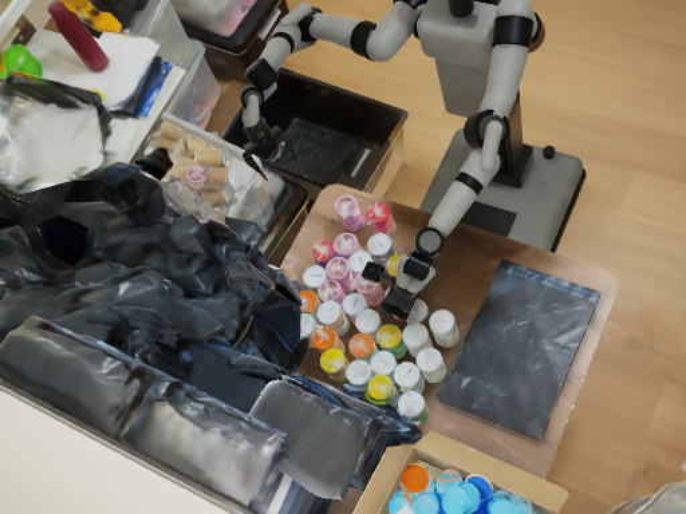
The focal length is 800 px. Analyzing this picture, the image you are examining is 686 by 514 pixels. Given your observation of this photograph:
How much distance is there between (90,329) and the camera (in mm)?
1874

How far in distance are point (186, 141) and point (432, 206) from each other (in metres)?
0.883

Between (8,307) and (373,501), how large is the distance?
39.82 inches

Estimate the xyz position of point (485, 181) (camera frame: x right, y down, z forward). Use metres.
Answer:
(0.316, -0.168, 1.777)

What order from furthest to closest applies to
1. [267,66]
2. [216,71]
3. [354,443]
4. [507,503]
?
[216,71] → [267,66] → [507,503] → [354,443]

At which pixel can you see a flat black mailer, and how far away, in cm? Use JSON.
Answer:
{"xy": [531, 344], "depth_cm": 193.1}

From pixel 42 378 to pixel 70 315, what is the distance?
0.597m

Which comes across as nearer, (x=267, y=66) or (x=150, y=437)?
(x=150, y=437)

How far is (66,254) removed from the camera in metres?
2.174

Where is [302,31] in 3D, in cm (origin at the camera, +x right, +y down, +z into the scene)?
(-10.8, -59.5, 211.4)

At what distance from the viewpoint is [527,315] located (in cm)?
196.4

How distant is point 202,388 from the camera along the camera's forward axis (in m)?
1.786

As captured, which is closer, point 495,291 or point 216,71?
point 495,291

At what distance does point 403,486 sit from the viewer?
1762 mm

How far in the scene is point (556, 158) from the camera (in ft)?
9.014

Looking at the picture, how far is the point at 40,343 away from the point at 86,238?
87.1cm

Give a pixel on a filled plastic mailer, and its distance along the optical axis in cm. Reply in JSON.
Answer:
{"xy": [215, 434], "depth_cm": 136.5}

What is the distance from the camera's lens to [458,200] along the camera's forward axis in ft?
5.790

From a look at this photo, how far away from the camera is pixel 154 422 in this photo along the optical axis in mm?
1378
